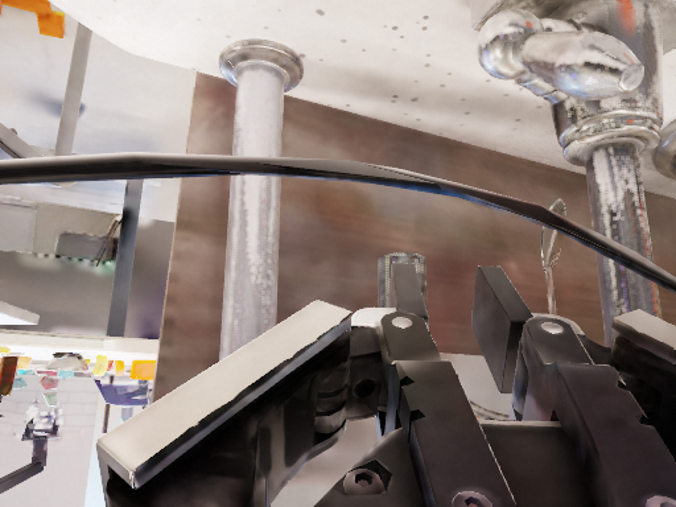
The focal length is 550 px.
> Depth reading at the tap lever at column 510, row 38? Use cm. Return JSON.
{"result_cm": 19.5}
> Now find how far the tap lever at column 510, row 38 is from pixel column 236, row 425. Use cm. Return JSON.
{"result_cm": 16.7}
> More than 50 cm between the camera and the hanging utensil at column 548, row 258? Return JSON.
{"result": false}
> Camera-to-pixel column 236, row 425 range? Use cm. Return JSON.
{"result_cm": 9.3}
